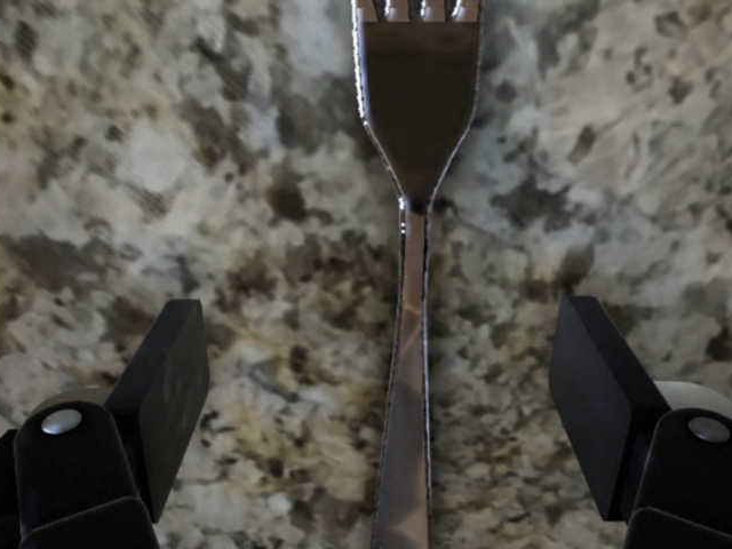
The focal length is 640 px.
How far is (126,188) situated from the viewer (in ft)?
0.431

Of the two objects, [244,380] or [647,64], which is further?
[244,380]

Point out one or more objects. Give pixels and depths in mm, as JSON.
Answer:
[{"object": "silver fork", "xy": [402, 64], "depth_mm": 116}]

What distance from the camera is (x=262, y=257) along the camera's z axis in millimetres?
137

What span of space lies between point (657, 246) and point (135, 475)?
10.8cm

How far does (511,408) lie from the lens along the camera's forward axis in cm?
15.1

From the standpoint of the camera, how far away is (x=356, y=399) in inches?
5.98

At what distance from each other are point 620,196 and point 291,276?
70 mm

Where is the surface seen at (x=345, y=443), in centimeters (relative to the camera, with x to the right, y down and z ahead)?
(-0.5, 4.2, 15.8)

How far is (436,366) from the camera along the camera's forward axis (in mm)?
147

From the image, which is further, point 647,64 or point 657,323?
point 657,323

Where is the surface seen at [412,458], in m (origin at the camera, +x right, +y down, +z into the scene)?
(0.011, 0.044, 0.153)

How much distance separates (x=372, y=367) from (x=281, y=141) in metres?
0.056

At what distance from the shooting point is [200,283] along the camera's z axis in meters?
0.140

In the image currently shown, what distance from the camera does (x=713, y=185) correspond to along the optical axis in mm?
126

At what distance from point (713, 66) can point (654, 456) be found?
7.7 cm

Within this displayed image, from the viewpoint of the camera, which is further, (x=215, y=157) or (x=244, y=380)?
(x=244, y=380)

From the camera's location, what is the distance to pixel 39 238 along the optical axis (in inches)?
5.41
